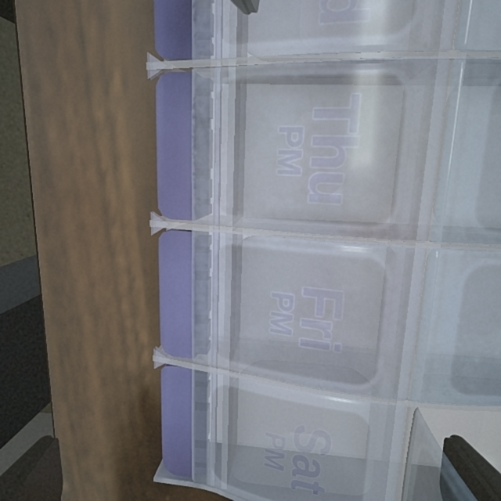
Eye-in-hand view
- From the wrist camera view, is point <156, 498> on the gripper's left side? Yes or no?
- yes
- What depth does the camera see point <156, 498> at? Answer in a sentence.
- I'd say 12.2 cm.
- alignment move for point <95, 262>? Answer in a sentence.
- That's 4.2 cm left and 3.0 cm up.
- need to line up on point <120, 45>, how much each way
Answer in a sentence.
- Jog 3.1 cm left and 8.4 cm up.
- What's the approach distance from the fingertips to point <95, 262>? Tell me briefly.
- Looks like 3.9 cm.
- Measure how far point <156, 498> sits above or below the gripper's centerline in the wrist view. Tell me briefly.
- Around 4.4 cm down, I think.
